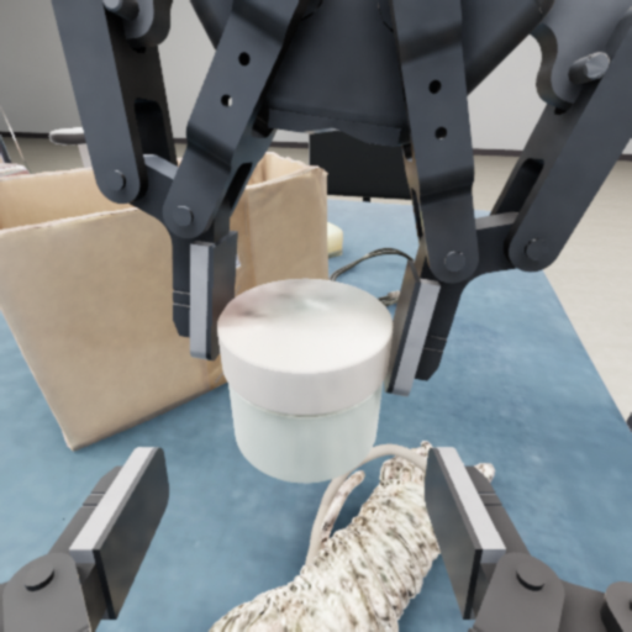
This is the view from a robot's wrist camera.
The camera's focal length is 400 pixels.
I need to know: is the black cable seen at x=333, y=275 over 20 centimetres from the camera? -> yes
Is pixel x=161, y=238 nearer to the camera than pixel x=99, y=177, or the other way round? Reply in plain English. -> Of pixel x=99, y=177 and pixel x=161, y=238, nearest the camera position is pixel x=99, y=177.
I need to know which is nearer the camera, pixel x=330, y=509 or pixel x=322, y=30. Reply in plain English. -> Between pixel x=330, y=509 and pixel x=322, y=30, the one closer to the camera is pixel x=322, y=30.
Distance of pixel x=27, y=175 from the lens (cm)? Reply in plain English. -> Pixel x=27, y=175 has a depth from the camera of 30.8 centimetres.
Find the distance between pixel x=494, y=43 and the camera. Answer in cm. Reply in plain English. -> The camera sees pixel x=494, y=43 at a depth of 8.4 centimetres.
